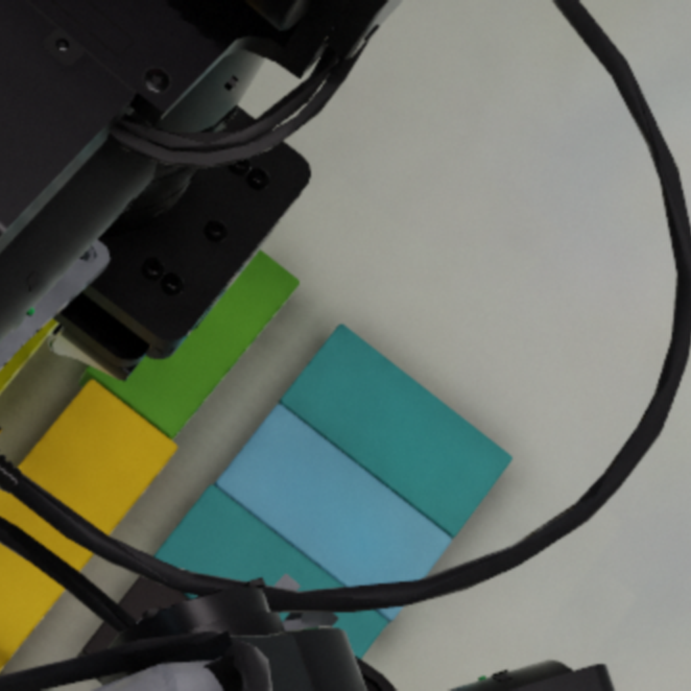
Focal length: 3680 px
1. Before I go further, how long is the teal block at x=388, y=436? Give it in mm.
62
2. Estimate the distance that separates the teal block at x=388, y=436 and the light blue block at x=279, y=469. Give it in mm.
34
